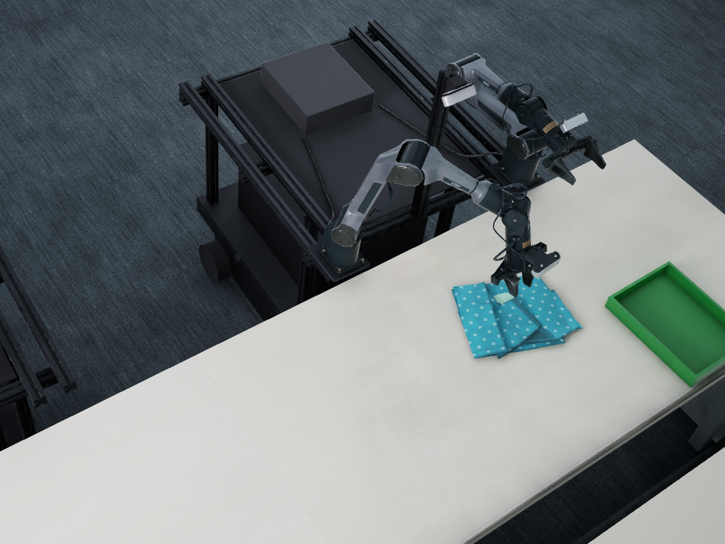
Is the distance from the camera to pixel (472, 404) smaller than the distance from the camera to pixel (436, 195)? True or false?
True
So which is further, pixel (103, 292) or the box located at (683, 310)?
Pixel (103, 292)
How far away from the viewer does pixel (403, 539) sit? Round it. Write numbers in words.
Two hundred sixteen centimetres
distance camera pixel (412, 199)
Round it. Write numbers in words.
Two hundred eighty centimetres
How far does the box located at (683, 310) sit from pixel (516, 152)? Round it. Write numbers in words.
Fifty-nine centimetres
need distance pixel (103, 292) to pixel (412, 199)
Round it. Write numbers in words.
One hundred twenty-one centimetres
What's the distance to pixel (413, 115) from the camera position? Round it. Write numbers in words.
Three hundred one centimetres
Report the depth value at pixel (516, 152). Round it. Write numbers in words.
Two hundred seventy-three centimetres
